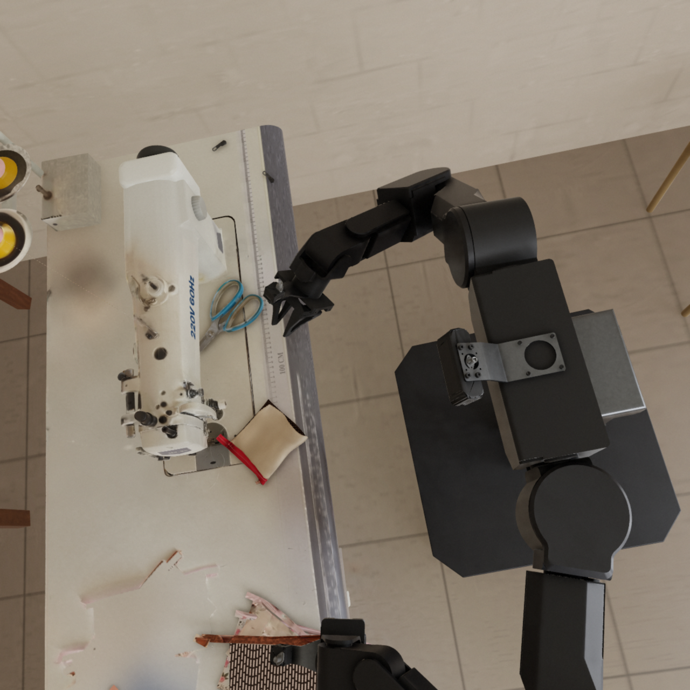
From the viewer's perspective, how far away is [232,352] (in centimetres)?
121.8

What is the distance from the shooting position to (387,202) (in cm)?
114.0

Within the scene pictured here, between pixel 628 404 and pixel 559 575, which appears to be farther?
pixel 628 404

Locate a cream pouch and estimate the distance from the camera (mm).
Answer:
(264, 437), 1152 mm

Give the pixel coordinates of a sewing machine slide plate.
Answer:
(207, 460)

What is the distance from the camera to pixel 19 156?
1.189 meters

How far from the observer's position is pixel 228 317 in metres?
1.228

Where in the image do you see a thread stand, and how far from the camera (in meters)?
(10, 215), 1.153 meters

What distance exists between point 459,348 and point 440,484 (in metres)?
0.895

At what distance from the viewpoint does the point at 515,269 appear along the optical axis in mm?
846

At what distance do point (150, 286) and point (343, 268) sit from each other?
0.322 m

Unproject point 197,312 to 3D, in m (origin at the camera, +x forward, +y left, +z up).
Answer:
(1.075, 0.256, 0.056)

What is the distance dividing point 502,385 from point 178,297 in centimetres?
54.6

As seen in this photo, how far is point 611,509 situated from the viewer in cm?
74.7

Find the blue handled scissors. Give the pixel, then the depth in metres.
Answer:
(216,326), 1.230 metres

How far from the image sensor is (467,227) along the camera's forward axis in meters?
0.869

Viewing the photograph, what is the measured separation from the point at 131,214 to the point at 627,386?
0.851 m

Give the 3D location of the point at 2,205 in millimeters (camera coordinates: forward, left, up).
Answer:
(1195, 658, 269)

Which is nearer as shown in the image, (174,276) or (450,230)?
(450,230)

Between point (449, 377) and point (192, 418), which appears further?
point (192, 418)

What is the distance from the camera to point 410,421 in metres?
1.646

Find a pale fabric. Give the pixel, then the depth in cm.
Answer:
(274, 625), 105.4 cm
